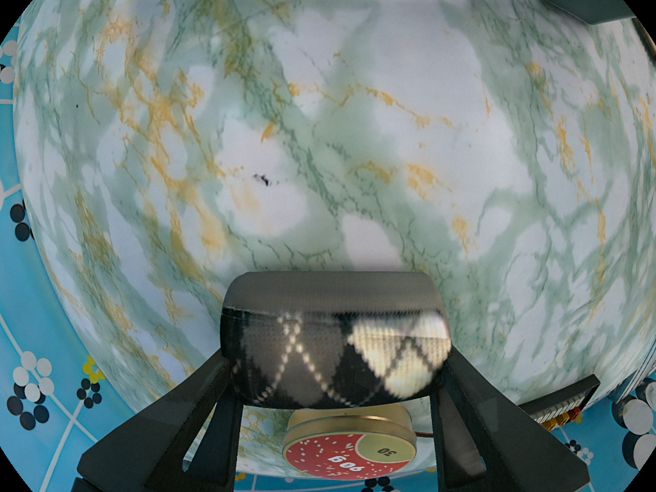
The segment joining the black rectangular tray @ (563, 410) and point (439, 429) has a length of 0.229m.
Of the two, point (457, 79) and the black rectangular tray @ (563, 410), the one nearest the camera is point (457, 79).
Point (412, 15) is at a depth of 0.083m.
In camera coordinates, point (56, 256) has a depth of 0.143m.
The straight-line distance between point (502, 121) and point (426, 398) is 0.182m.
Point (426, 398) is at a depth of 0.161m.
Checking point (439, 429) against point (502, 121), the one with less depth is point (439, 429).
